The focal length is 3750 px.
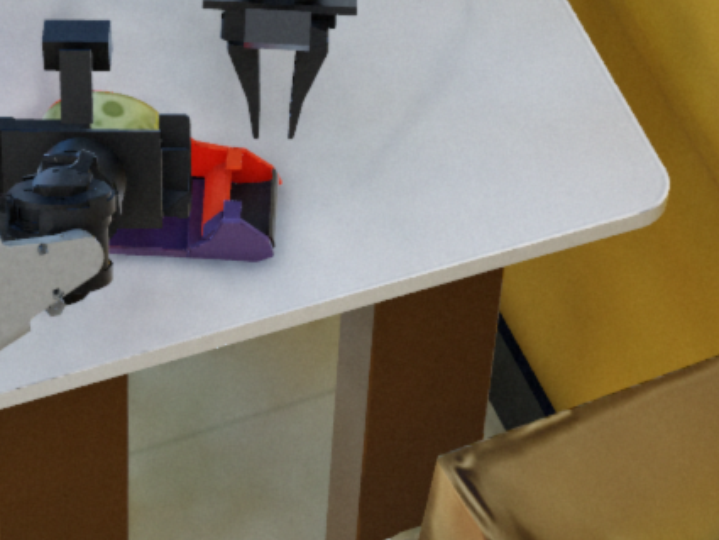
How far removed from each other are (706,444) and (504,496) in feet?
0.49

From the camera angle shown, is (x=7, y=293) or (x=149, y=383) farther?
(x=149, y=383)

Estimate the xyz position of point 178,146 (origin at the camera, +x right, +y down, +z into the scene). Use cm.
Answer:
(-11.7, -8.0, 243.0)

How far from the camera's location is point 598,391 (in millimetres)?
3177

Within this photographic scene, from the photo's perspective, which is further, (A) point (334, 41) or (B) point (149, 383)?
(B) point (149, 383)

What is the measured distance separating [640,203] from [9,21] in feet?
1.54

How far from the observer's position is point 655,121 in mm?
2874

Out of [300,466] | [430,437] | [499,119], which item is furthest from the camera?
[300,466]

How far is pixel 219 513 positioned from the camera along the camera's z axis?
131.57 inches

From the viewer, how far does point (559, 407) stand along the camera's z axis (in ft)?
10.78

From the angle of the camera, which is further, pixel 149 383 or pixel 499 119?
pixel 149 383

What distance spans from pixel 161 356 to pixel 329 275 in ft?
0.43

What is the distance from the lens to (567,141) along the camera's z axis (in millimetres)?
2634

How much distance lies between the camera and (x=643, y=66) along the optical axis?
2.87 m

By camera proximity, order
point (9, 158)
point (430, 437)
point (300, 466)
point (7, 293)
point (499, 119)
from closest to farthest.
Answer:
point (7, 293) → point (9, 158) → point (499, 119) → point (430, 437) → point (300, 466)

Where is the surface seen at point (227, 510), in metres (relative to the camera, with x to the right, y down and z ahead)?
(-0.118, 0.214, 3.344)

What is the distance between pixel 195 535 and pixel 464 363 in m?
0.54

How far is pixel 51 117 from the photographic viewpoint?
99.27 inches

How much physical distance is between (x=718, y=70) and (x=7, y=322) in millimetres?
695

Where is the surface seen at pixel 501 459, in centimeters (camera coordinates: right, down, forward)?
(9.3, 12.4, 245.8)

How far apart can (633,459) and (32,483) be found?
0.50 meters

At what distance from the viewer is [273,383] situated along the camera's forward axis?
3.43 meters

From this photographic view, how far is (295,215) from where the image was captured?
2.58 meters
